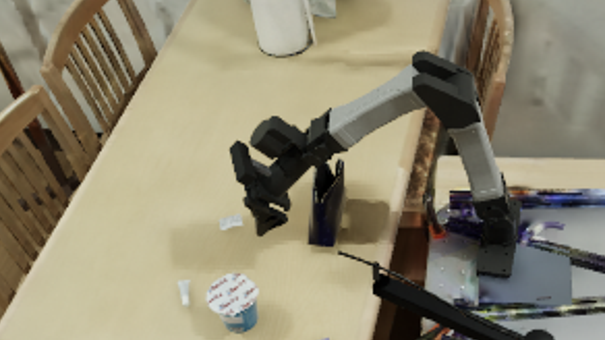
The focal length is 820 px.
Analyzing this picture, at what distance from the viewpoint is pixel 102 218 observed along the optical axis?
6.099 ft

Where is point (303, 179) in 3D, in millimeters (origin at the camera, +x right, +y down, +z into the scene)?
(4, 22, 1866)

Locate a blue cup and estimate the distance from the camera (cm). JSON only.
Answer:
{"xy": [235, 293], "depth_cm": 155.9}

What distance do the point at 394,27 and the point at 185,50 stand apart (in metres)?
0.58

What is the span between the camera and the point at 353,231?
173.6 cm

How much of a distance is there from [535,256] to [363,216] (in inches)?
14.78

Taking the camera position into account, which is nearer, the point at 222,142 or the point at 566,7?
the point at 222,142

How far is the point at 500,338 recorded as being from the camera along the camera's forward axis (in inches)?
38.27

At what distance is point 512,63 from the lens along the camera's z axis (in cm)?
246.6

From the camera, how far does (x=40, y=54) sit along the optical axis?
2.90 metres

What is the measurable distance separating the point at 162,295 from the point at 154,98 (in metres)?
0.65

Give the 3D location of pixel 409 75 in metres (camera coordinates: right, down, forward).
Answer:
(0.179, -0.156, 1.364)

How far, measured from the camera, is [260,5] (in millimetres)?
2102

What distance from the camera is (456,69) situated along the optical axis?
139.1 centimetres

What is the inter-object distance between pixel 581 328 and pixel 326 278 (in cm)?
50.6

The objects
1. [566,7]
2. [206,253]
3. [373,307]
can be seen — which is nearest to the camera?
[373,307]

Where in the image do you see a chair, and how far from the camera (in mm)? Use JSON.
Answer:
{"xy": [79, 121], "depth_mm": 2226}

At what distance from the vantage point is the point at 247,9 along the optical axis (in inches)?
93.92

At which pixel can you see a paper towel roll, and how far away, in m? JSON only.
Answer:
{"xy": [278, 19], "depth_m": 2.117}
